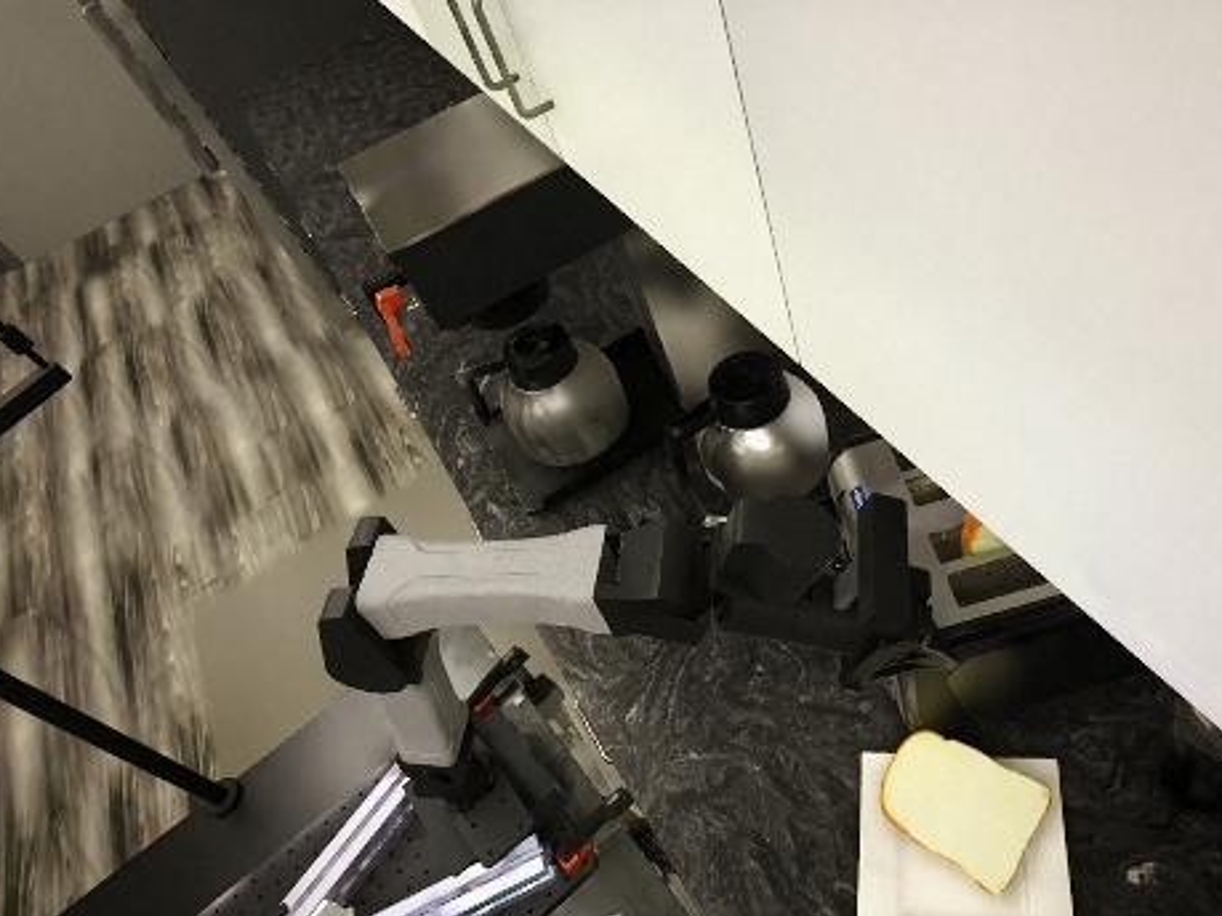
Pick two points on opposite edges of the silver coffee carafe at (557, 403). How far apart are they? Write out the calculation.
Real size ≈ 21.0 cm
Edges: (479, 415), (625, 394)
Size in pixels = √((625 - 479)² + (415 - 394)²) = 148 px
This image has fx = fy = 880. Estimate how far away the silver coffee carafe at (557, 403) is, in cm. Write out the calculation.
Depth = focal length · real size / size in pixels = 880 · 21.0 / 148 = 124.9 cm
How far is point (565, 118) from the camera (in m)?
0.764
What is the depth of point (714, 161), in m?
0.534
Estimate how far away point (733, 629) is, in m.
0.621
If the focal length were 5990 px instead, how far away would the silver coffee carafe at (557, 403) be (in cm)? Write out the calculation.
Depth = focal length · real size / size in pixels = 5990 · 21.0 / 148 = 849.9 cm
